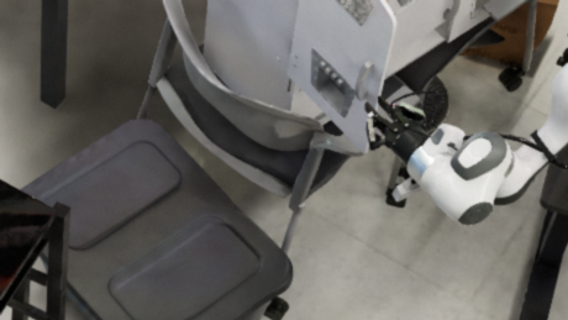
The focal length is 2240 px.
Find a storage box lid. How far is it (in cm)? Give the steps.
Position in the image: (121, 195)
Edges: (74, 296), (222, 190)
Span in the image = sqrt((222 - 74)^2 + (296 - 190)^2) = 182 px
True span ≈ 43.7 cm
Distance = focal length * true span / span in the image = 2240 * 43.7 / 182 = 537.8 cm
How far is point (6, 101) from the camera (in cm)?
559.4
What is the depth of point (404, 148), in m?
4.366
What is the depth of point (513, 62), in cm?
581.5
